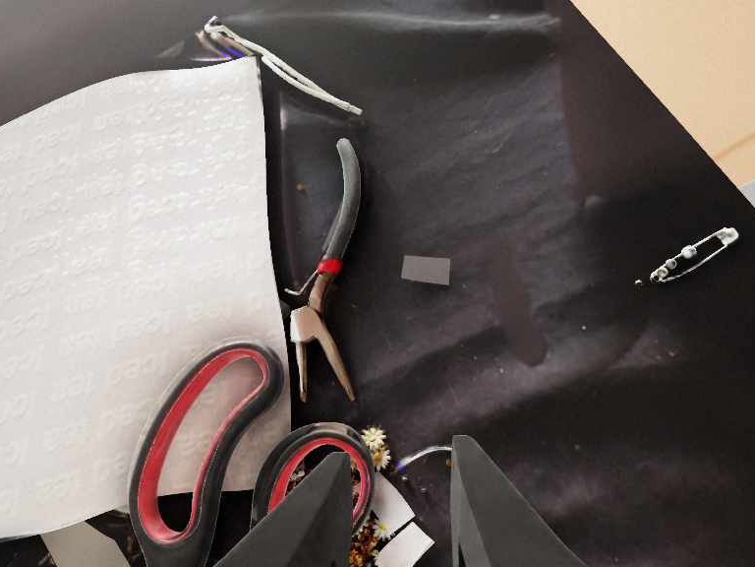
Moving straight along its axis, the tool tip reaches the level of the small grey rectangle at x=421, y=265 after 128 mm.
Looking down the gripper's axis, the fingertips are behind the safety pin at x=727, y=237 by 116 mm.
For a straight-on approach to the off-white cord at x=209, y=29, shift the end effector 107 mm left and 94 mm up.
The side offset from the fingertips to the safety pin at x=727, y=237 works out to 123 mm right.
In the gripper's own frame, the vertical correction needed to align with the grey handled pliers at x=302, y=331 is 31 mm down.
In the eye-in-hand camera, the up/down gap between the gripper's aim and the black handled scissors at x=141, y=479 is 73 mm down.
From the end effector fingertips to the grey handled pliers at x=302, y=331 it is 128 mm.
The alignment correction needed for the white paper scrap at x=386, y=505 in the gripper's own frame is 10 mm left and 82 mm down.
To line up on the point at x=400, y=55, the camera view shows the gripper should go up.
